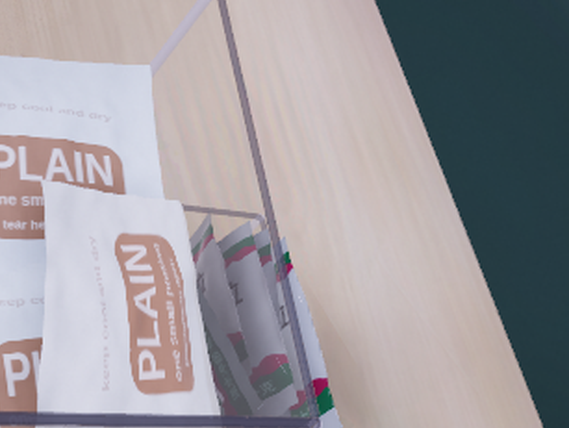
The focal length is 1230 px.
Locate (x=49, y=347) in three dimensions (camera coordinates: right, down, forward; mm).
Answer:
(-51, 29, 269)

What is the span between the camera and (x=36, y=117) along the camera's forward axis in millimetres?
318

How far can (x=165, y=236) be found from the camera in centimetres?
31.2

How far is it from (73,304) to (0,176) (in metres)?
0.047

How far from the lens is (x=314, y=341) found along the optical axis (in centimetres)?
39.1

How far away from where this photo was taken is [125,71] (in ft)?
1.108

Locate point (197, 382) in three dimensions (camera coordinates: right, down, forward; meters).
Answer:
(-0.021, 0.041, 0.297)

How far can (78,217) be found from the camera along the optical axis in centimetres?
29.4

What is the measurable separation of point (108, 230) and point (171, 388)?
42 millimetres

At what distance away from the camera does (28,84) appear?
325mm

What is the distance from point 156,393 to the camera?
284 mm

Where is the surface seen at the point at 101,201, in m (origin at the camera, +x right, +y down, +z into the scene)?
(-0.045, -0.003, 0.303)

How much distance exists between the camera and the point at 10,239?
0.992 ft

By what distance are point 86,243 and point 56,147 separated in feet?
0.122

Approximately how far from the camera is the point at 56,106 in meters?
0.323

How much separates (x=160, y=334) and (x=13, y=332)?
0.034 metres

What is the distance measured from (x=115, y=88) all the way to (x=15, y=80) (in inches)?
1.06
